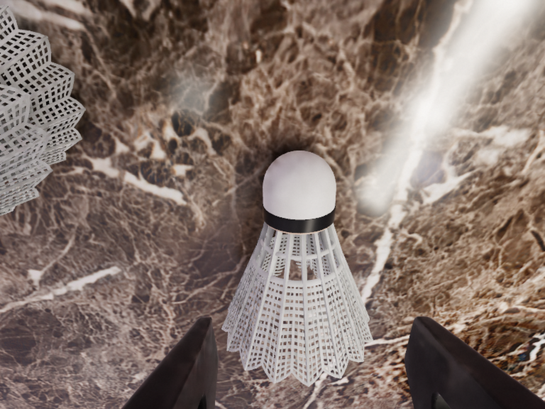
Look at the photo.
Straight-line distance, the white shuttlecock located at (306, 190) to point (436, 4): 3 inches.
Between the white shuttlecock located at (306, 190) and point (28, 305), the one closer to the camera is the white shuttlecock located at (306, 190).
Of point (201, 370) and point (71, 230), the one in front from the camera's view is point (201, 370).
